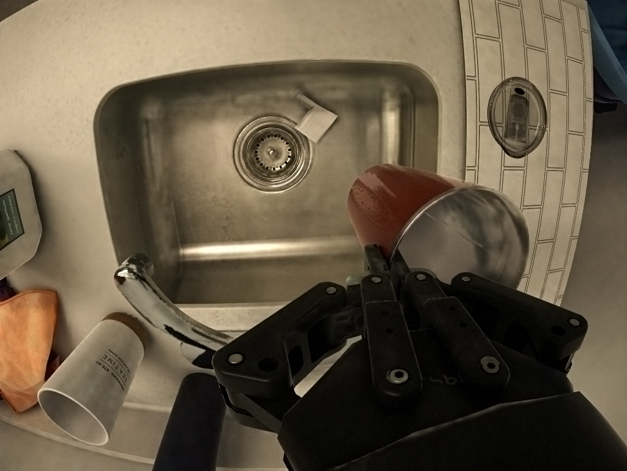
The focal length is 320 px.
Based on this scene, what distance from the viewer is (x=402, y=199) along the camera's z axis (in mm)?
163

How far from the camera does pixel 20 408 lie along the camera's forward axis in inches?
13.55

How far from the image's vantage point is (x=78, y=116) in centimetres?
27.5

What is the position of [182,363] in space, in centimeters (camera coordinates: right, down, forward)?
(-18.2, 17.7, 39.5)

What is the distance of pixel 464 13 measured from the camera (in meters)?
0.257

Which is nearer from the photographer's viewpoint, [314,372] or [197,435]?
[197,435]

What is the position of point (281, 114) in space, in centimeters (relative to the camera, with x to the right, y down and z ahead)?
(-4.6, -17.4, 43.7)

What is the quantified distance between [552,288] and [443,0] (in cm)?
41.8

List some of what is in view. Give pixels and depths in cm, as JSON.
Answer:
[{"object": "sink drain strainer", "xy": [275, 163], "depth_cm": 49.1}, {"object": "white cup", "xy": [112, 359], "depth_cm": 28.6}, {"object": "faucet spout", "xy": [136, 285], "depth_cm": 18.8}]

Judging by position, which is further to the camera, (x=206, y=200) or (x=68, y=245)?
(x=206, y=200)

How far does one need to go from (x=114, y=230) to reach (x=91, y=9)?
0.267 m

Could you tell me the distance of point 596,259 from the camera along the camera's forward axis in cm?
48.5

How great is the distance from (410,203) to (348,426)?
0.371 feet

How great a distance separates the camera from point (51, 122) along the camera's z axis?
0.894ft

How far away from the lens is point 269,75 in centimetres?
38.8

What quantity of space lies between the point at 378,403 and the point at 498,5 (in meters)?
0.400

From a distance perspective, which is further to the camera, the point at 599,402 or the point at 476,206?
the point at 599,402

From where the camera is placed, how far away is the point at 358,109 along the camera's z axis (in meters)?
0.438
